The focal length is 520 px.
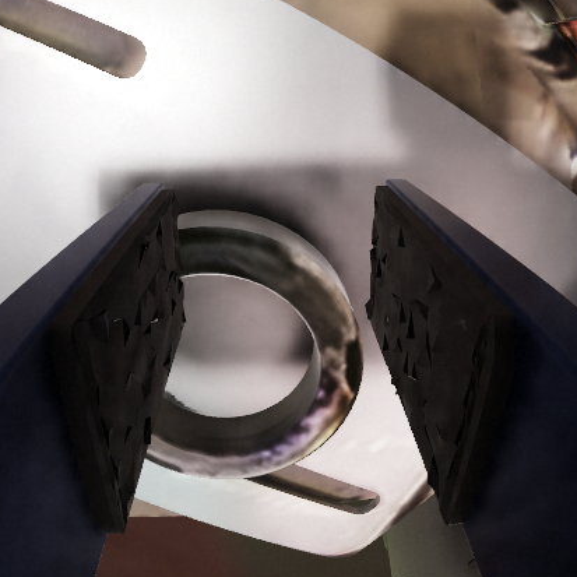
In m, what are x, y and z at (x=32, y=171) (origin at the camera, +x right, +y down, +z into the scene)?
(-0.061, -0.027, 0.111)

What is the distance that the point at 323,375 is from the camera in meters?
0.116

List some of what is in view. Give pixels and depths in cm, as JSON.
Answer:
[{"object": "grey metal ring", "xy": [247, 447], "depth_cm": 12.6}]

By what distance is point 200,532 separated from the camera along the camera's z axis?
1207 millimetres

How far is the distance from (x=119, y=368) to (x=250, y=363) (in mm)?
83

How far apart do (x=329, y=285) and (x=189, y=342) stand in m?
0.043

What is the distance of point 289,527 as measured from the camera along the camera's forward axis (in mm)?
158

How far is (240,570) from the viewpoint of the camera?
1.274m

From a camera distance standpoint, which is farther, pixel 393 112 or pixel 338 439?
pixel 338 439

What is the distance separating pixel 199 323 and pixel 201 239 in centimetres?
3.2

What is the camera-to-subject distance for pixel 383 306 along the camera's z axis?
0.265ft

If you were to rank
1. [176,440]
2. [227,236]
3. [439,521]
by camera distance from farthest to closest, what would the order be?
[439,521] → [176,440] → [227,236]

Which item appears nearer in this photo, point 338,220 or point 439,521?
point 338,220

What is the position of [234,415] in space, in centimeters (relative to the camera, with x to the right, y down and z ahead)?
(-1.5, 3.5, 13.9)

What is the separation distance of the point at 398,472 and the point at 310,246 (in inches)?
3.13

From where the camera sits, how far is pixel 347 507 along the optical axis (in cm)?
15.9

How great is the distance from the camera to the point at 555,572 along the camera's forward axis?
31 mm

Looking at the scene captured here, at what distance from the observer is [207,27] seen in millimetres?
101
